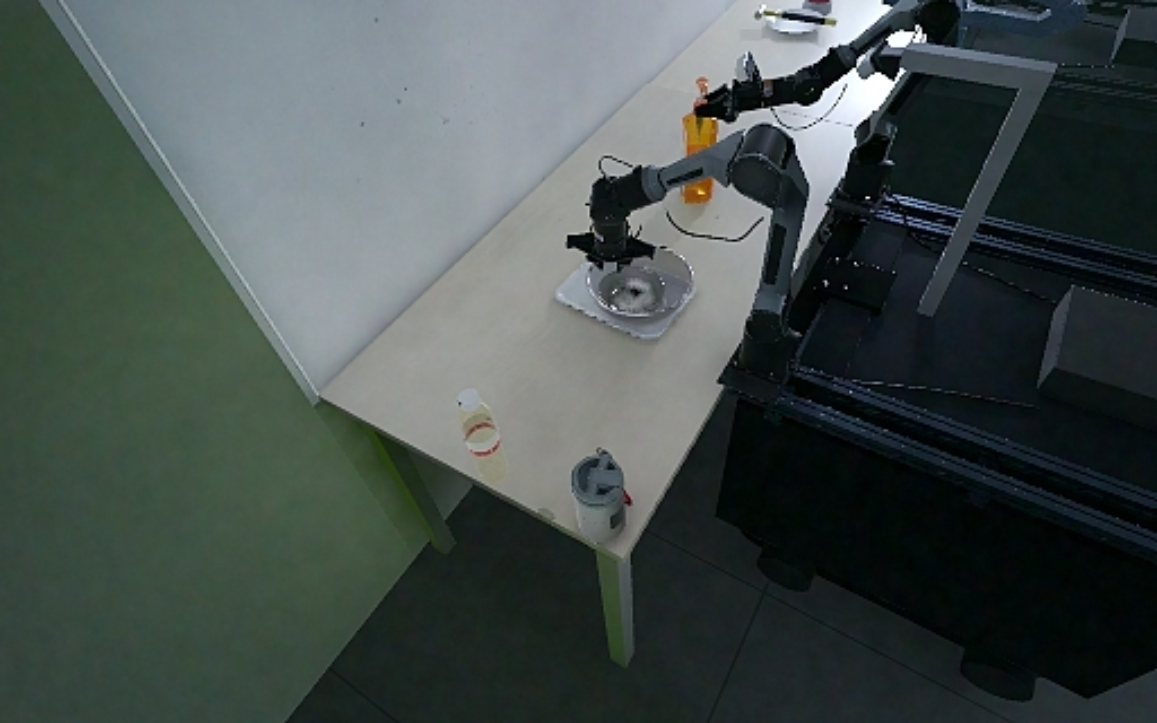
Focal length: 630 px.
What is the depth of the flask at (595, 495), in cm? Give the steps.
Actual size ≈ 7.5 cm
Edge pixels: (574, 500), (625, 490)
Apparent size = sqrt((625 - 574)^2 + (500 - 490)^2) = 52 px
Depth = focal length * actual size / apparent size = 630 * 7.5 / 52 = 90.9 cm
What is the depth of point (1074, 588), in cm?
103.9
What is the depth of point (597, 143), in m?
1.763
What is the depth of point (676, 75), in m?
2.002
